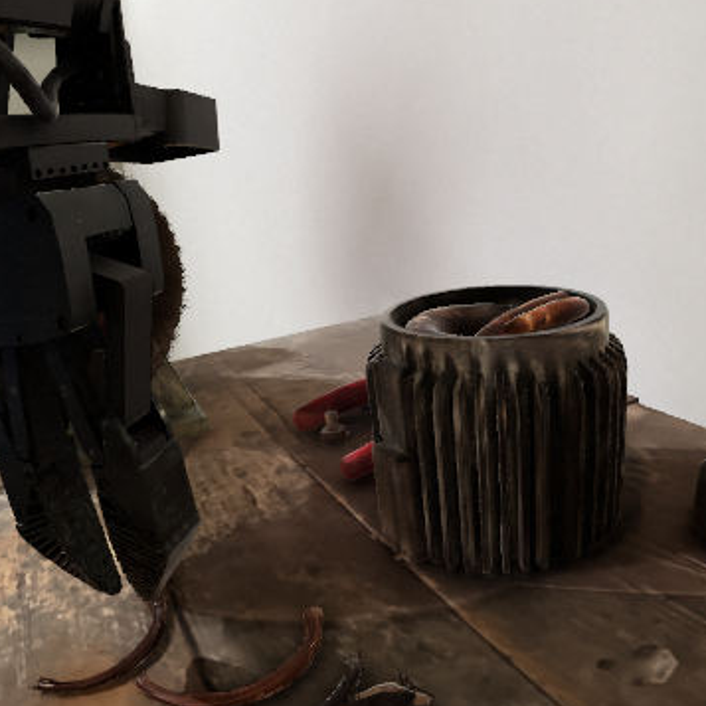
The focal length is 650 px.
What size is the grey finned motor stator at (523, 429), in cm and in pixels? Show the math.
Physical size ≈ 13.2 cm
Endpoints: (371, 429), (626, 429)
Size in the image = 626 − 371 = 255 px
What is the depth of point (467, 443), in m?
0.29
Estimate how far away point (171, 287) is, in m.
0.38
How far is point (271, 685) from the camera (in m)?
0.24
